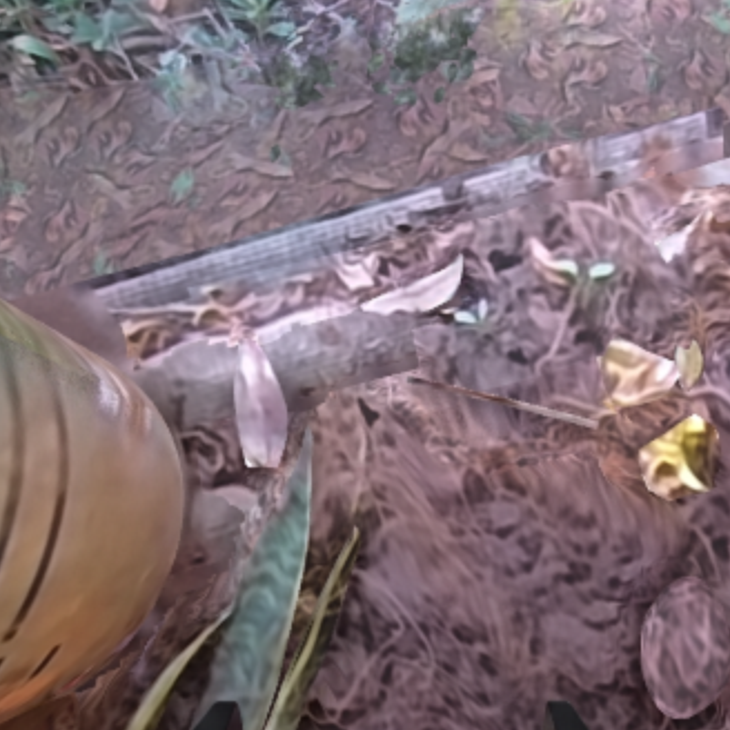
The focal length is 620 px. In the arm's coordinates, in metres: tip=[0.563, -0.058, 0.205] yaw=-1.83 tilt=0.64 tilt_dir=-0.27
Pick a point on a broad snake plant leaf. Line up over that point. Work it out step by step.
Broad snake plant leaf: at (257, 639)
Going straight down, the gripper lands at: (402, 596)
Offset right in the image ≈ -0.063 m
Offset up in the image ≈ -0.020 m
Image right, in the arm's axes = (cos(yaw), sin(yaw)) = (cos(-1.83), sin(-1.83)) = (-0.256, -0.967)
Image up, in the arm's axes = (-sin(yaw), cos(yaw)) = (0.967, -0.256)
Move = offset right · image right + offset up · image up = -0.063 · (-0.256, -0.967) + (-0.020) · (0.967, -0.256) = (-0.003, 0.066) m
Target = tip + move = (0.563, -0.058) + (-0.003, 0.066) = (0.560, 0.008) m
Distance to move = √((-0.003)² + 0.066²) = 0.066 m
Already lined up (within 0.02 m)? 0.066 ≥ 0.02, so no
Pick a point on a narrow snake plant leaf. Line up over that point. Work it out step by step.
Narrow snake plant leaf: at (297, 682)
Going straight down, the gripper lands at: (402, 596)
Offset right in the image ≈ -0.043 m
Offset up in the image ≈ -0.033 m
Image right, in the arm's axes = (cos(yaw), sin(yaw)) = (cos(-1.83), sin(-1.83)) = (-0.256, -0.967)
Image up, in the arm's axes = (-sin(yaw), cos(yaw)) = (0.967, -0.256)
Move = offset right · image right + offset up · image up = -0.043 · (-0.256, -0.967) + (-0.033) · (0.967, -0.256) = (-0.021, 0.050) m
Target = tip + move = (0.563, -0.058) + (-0.021, 0.050) = (0.542, -0.008) m
Distance to move = √((-0.021)² + 0.050²) = 0.054 m
Already lined up (within 0.02 m)? 0.054 ≥ 0.02, so no
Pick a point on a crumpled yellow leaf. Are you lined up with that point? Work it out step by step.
Crumpled yellow leaf: at (684, 475)
Going straight down, the gripper lands at: (402, 596)
Offset right in the image ≈ 0.118 m
Offset up in the image ≈ 0.049 m
Image right, in the arm's axes = (cos(yaw), sin(yaw)) = (cos(-1.83), sin(-1.83)) = (-0.256, -0.967)
Image up, in the arm's axes = (-sin(yaw), cos(yaw)) = (0.967, -0.256)
Move = offset right · image right + offset up · image up = 0.118 · (-0.256, -0.967) + 0.049 · (0.967, -0.256) = (0.017, -0.127) m
Target = tip + move = (0.563, -0.058) + (0.017, -0.127) = (0.580, -0.185) m
Distance to move = √(0.017² + (-0.127)²) = 0.128 m
Lined up (within 0.02 m)? 0.128 ≥ 0.02, so no
